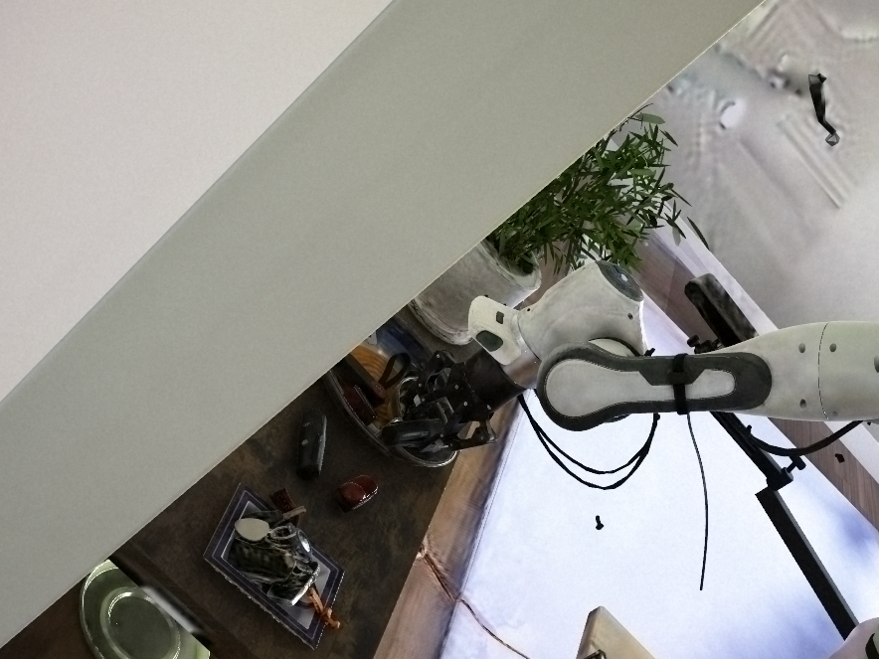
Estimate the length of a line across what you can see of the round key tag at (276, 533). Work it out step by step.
Physical span ≈ 8.9 cm
Endpoints: (235, 520), (310, 544)
Span in the image = √((310 - 235)² + (544 - 520)²) = 79 px
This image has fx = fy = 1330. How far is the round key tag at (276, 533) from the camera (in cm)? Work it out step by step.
Distance from the camera = focal length × physical span / span in the image = 1330 × 8.9 / 79 = 149.8 cm
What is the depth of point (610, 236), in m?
2.039
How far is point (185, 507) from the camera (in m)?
1.477
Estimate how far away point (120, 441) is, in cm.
90.3
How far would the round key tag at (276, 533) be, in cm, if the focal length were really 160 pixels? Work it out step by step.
Distance from the camera = focal length × physical span / span in the image = 160 × 8.9 / 79 = 18.0 cm
